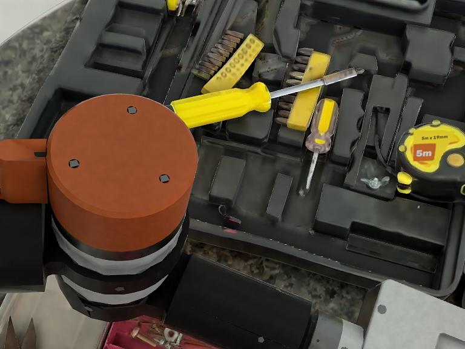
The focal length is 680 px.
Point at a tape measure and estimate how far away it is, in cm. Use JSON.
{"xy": [433, 155], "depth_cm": 56.8}
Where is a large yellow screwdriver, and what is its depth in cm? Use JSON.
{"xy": [244, 99], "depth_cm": 61.1}
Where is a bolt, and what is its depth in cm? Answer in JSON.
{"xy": [135, 334], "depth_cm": 52.6}
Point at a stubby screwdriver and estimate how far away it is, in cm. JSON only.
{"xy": [324, 128], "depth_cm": 61.7}
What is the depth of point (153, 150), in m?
0.31
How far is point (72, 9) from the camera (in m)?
0.74
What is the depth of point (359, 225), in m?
0.58
